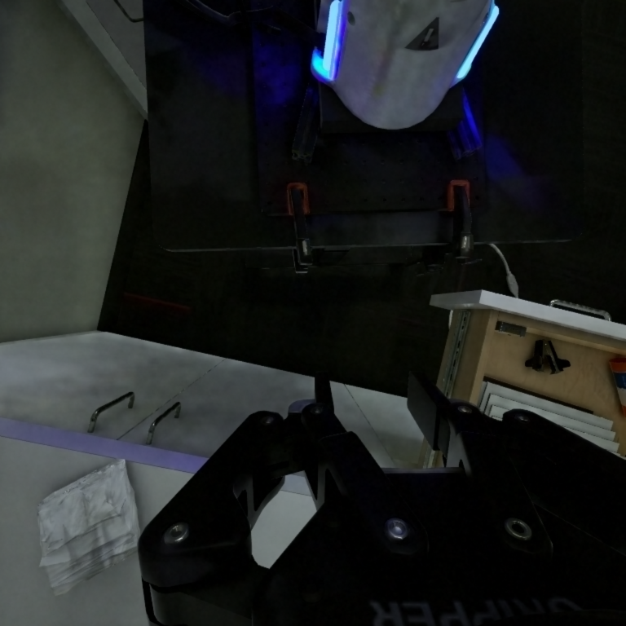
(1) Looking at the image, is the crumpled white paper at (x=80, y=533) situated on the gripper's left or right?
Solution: left
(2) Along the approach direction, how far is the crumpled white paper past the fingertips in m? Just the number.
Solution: 0.087
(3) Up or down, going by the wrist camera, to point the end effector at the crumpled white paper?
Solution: down
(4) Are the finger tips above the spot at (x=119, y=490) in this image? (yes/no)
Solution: yes
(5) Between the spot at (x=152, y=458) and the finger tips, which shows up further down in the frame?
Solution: the spot at (x=152, y=458)
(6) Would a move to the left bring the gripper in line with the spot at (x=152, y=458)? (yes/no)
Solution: yes
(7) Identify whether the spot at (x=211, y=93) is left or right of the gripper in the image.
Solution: left
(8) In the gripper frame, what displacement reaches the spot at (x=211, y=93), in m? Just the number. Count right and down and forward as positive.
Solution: -0.159, -0.263, 0.318
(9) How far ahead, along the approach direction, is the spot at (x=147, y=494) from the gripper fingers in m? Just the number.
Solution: 0.137
